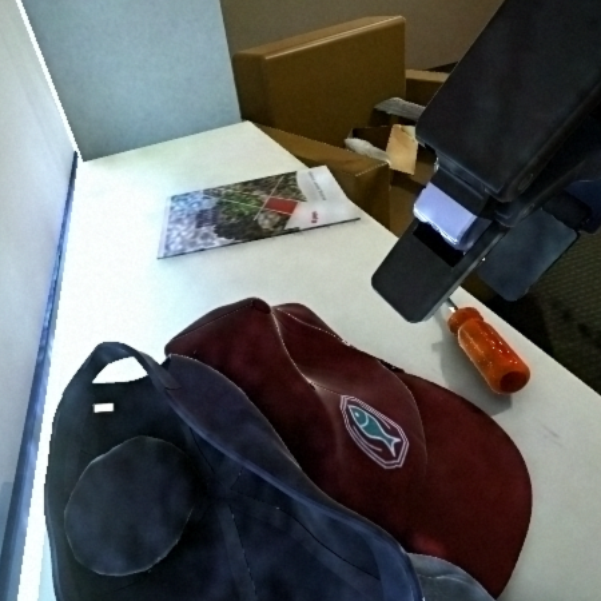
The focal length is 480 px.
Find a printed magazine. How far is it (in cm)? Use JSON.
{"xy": [253, 213], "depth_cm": 70.4}
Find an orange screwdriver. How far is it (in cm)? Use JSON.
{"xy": [469, 323], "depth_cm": 39.4}
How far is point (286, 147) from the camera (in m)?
1.236
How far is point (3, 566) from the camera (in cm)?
26.8
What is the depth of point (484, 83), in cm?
10.1
